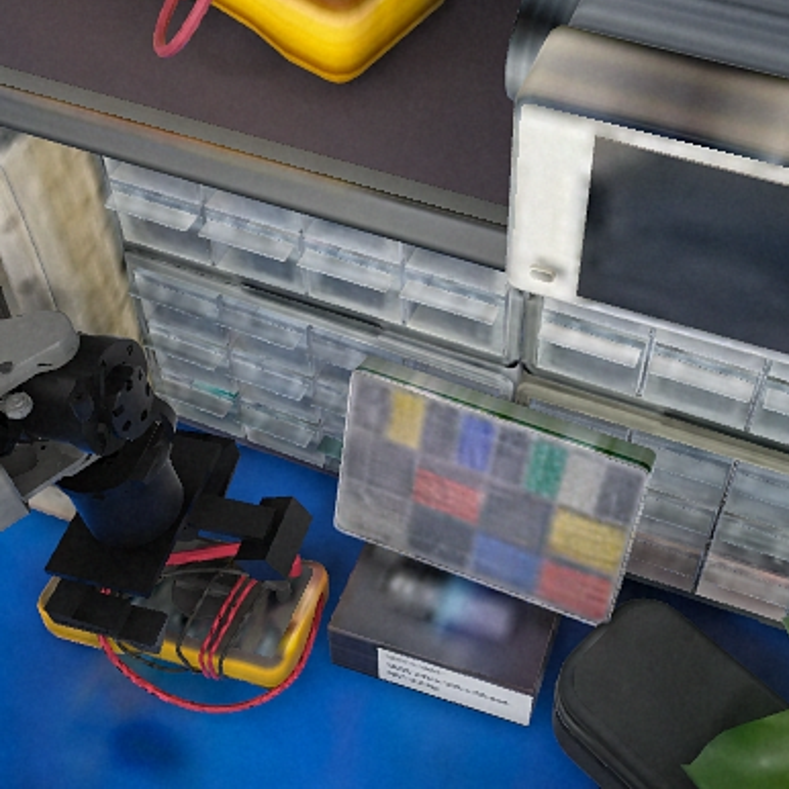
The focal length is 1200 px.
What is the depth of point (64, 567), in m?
0.688
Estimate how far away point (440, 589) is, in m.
0.792
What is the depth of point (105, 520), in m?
0.671
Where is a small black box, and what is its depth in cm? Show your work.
Pixel: (397, 595)
Opposite edges: (339, 599), (545, 668)
Span in the image = sqrt((545 - 339)**2 + (668 - 599)**2) = 217 px
Physical span ~ 14.1 cm
Distance = focal length * physical span / span in the image = 1200 * 14.1 / 217 = 78.0 cm
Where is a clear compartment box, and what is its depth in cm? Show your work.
Pixel: (528, 528)
Opposite edges: (343, 443), (633, 541)
Span in the image = sqrt((633 - 343)**2 + (541 - 443)**2) = 306 px
Physical span ~ 19.5 cm
Distance = focal length * physical span / span in the image = 1200 * 19.5 / 306 = 76.5 cm
